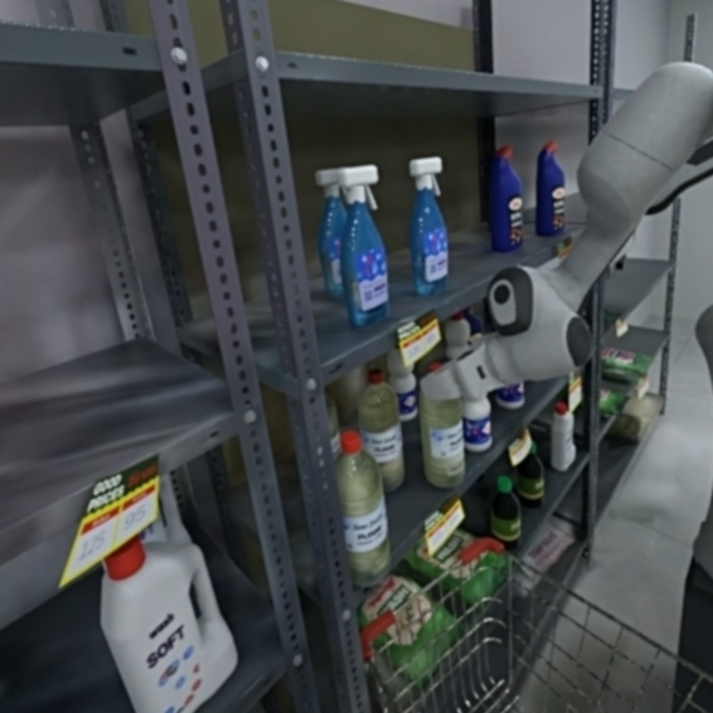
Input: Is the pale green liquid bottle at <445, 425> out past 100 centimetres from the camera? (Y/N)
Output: N
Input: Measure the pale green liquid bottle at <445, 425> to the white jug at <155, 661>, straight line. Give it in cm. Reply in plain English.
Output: Best guess: 53.2 centimetres.
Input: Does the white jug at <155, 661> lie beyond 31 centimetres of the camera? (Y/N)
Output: Y
